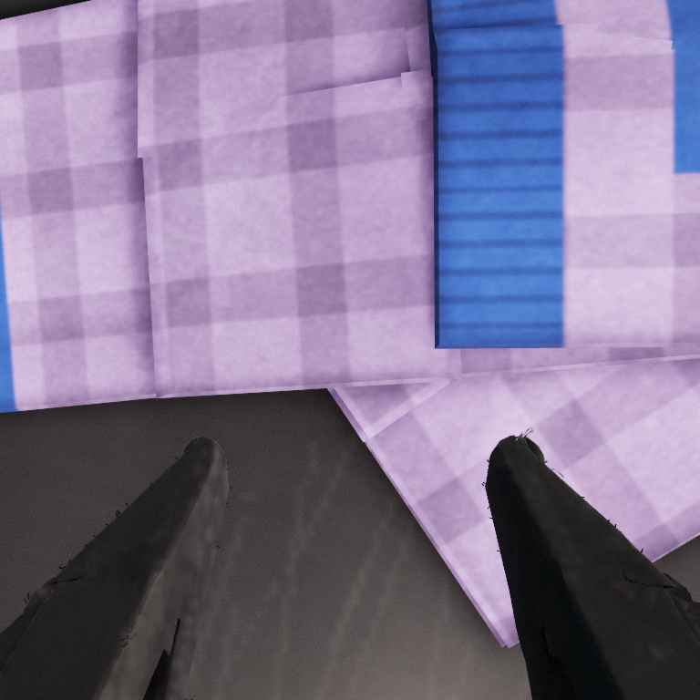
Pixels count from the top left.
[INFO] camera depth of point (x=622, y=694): 0.069 meters
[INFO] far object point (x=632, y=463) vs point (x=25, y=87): point (x=25, y=87)
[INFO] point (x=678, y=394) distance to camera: 0.205 meters
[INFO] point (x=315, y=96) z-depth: 0.215 meters
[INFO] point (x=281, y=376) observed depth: 0.215 meters
